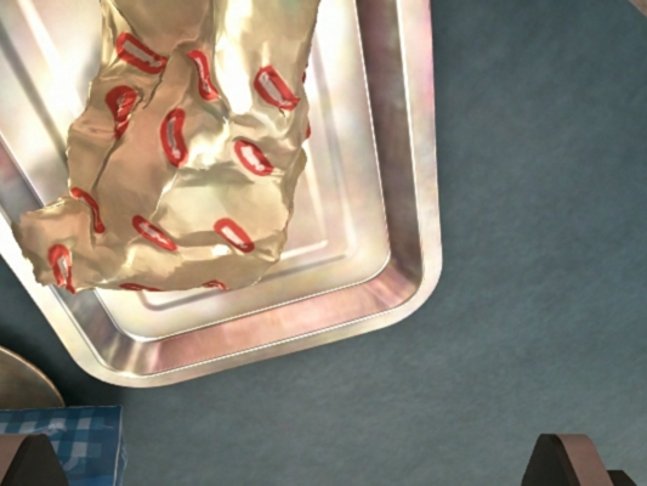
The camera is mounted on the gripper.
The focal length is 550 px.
From the viewpoint of this photo, the snack package at pixel (138,180) is 18.2 cm away.
The direct distance between the snack package at pixel (138,180) and the surface at (5,284) works out to 11.2 cm.
The distance between the lens and the surface at (257,480) is 38.1 cm.
The surface at (489,356) and the surface at (461,401) are 4.4 cm apart.
